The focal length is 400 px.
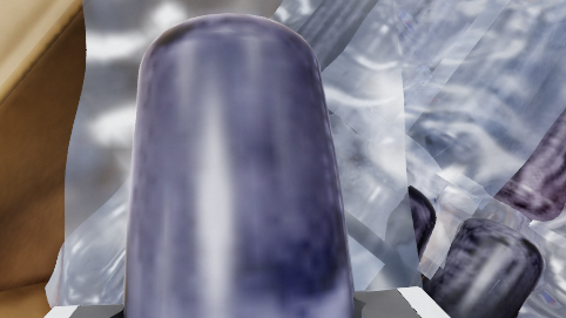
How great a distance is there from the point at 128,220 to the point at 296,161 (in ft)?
0.120

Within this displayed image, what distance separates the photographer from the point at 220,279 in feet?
0.217

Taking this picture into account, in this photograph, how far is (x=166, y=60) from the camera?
76 millimetres

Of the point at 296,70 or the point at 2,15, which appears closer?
the point at 296,70

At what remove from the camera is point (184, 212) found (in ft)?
0.225

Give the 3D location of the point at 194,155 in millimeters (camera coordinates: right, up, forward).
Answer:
(-16, 1, 70)

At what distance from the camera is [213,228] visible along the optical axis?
0.221 ft

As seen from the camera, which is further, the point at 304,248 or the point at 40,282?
the point at 40,282

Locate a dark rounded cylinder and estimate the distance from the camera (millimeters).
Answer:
(216, 187), 69 millimeters

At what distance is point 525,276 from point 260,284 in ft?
0.512

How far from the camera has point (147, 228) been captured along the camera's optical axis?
0.236 feet

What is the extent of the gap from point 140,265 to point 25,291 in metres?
0.155

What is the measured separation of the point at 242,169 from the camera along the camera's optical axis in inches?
2.73

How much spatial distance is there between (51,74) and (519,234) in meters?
0.196

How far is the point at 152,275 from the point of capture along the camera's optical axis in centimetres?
7.0

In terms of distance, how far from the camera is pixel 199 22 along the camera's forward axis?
0.250 feet

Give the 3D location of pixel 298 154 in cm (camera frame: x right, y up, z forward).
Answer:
(0.3, 0.1, 7.4)

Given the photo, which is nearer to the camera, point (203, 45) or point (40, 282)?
point (203, 45)
